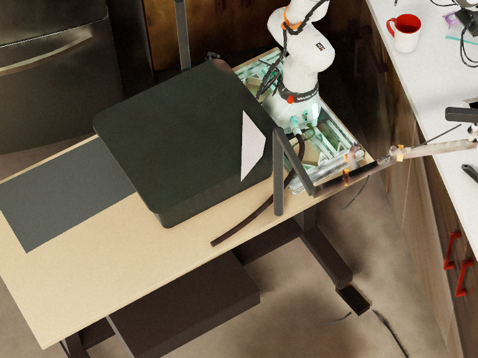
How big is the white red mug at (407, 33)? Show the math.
Physical span ≈ 12.6 cm
Edge pixels: (399, 15), (414, 49)
Span in pixels = sqrt((414 - 399)^2 + (49 - 15)^2) = 37 px
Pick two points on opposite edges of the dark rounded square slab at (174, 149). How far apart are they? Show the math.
Physical span ≈ 48.9 cm
Edge pixels: (125, 175), (261, 105)
Span in pixels = sqrt((261 - 125)^2 + (175 - 105)^2) = 153 px
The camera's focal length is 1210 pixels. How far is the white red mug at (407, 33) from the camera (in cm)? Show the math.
Depth = focal length * physical span / span in pixels = 1210 * 12.6 / 37 = 412.1 cm
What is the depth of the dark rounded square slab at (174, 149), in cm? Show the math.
Depth = focal length * physical span / span in pixels = 1210 * 48.9 / 153 = 386.7 cm
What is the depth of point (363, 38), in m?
4.466
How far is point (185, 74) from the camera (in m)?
3.888
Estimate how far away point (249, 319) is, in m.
4.513
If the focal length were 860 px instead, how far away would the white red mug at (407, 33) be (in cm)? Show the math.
Depth = focal length * physical span / span in pixels = 860 * 12.6 / 37 = 292.9 cm
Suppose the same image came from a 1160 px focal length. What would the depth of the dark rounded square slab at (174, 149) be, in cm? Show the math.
Depth = focal length * physical span / span in pixels = 1160 * 48.9 / 153 = 370.7 cm
